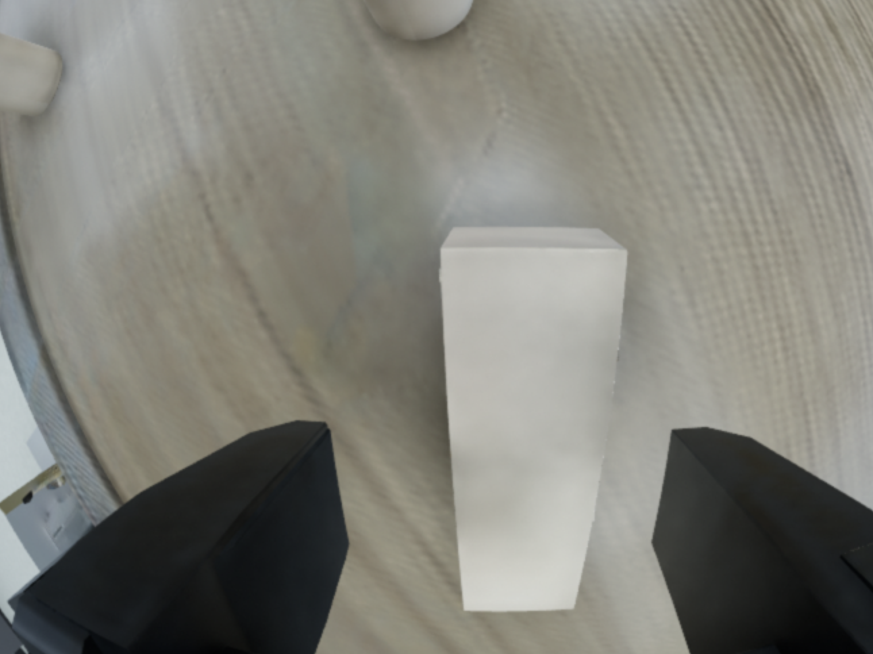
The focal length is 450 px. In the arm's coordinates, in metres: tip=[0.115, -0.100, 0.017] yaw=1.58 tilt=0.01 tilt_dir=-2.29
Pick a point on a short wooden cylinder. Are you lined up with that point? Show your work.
Short wooden cylinder: at (415, 3)
Where the gripper would land: (500, 460)
Gap right in the picture ≈ -0.019 m
Gap up in the picture ≈ 0.097 m
Picture right, in the arm's axes = (cos(yaw), sin(yaw)) = (cos(1.58), sin(1.58)) = (-0.009, 1.000)
Picture up, in the arm's axes = (-sin(yaw), cos(yaw)) = (-1.000, -0.009)
Move = gap right × picture right + gap up × picture up = -0.019 × (-0.009, 1.000) + 0.097 × (-1.000, -0.009) = (-0.097, -0.020) m
Target = tip + move = (0.115, -0.100) + (-0.097, -0.020) = (0.018, -0.120) m
Distance to move = √((-0.097)² + (-0.020)²) = 0.099 m
Lined up (within 0.02 m)? 0.099 ≥ 0.02, so no
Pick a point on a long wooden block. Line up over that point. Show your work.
Long wooden block: at (530, 400)
Where the gripper would land: (500, 460)
Gap right in the picture ≈ 0.005 m
Gap up in the picture ≈ 0.013 m
Picture right, in the arm's axes = (cos(yaw), sin(yaw)) = (cos(1.58), sin(1.58)) = (-0.009, 1.000)
Picture up, in the arm's axes = (-sin(yaw), cos(yaw)) = (-1.000, -0.009)
Move = gap right × picture right + gap up × picture up = 0.005 × (-0.009, 1.000) + 0.013 × (-1.000, -0.009) = (-0.013, 0.005) m
Target = tip + move = (0.115, -0.100) + (-0.013, 0.005) = (0.102, -0.095) m
Distance to move = √((-0.013)² + 0.005²) = 0.014 m
Lined up before moving (within 0.02 m)? 0.014 < 0.02, so yes
